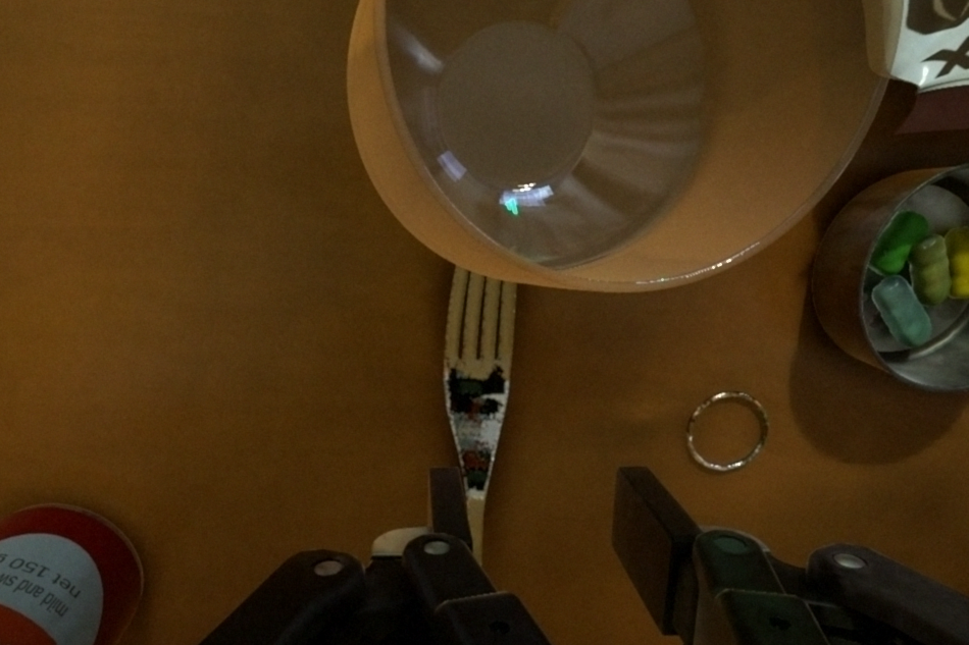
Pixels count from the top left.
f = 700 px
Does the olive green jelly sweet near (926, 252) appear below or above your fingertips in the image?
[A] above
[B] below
[A]
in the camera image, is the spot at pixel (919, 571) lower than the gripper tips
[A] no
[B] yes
[B]
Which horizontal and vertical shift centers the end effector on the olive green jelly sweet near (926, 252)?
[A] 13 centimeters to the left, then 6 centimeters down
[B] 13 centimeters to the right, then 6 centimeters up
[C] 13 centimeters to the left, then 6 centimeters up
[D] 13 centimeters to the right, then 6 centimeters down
[B]
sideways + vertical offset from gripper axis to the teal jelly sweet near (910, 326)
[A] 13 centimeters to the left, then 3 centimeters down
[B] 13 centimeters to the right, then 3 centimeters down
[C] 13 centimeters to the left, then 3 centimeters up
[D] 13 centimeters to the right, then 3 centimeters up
[D]
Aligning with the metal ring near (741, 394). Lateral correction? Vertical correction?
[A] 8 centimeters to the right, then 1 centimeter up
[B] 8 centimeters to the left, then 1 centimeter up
[A]
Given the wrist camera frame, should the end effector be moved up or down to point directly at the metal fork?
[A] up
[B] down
[A]
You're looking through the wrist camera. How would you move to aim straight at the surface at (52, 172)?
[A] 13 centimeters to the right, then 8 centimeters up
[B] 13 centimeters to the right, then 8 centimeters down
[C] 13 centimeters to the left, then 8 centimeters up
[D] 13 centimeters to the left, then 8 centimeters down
[C]
